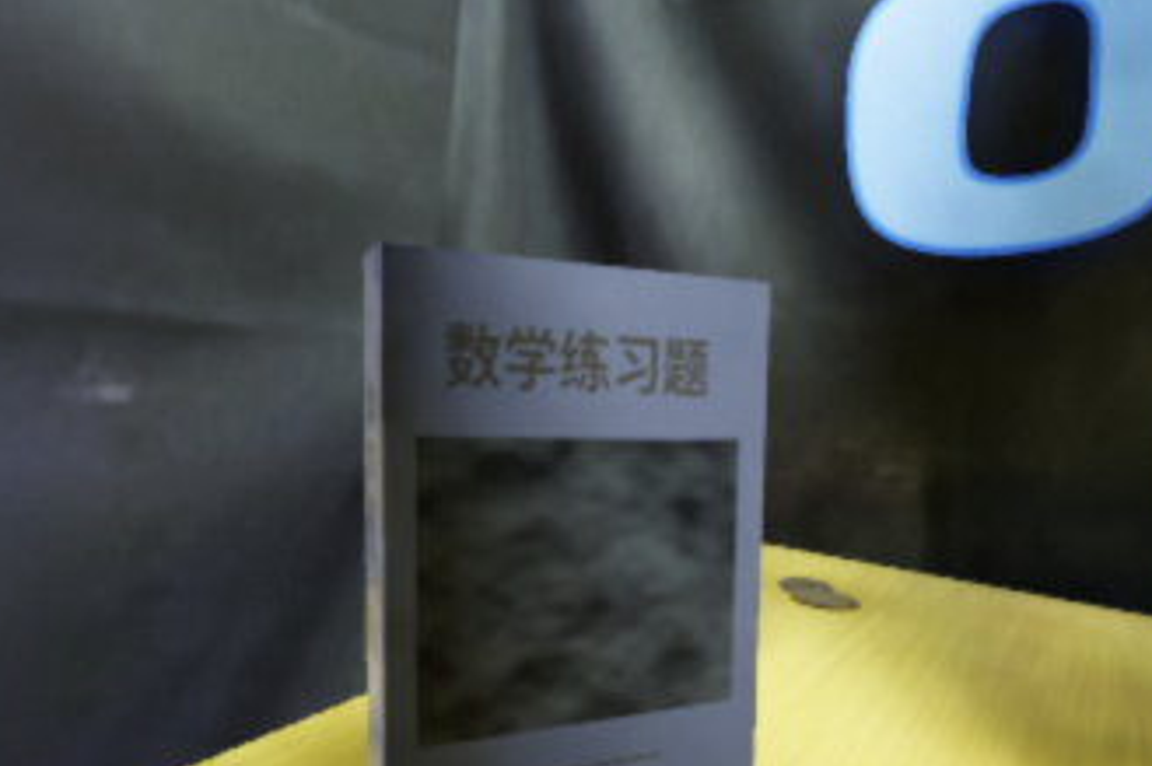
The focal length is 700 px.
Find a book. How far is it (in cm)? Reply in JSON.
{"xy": [632, 659], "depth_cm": 29.9}
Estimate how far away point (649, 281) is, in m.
0.289
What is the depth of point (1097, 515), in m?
0.684
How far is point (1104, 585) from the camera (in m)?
0.684
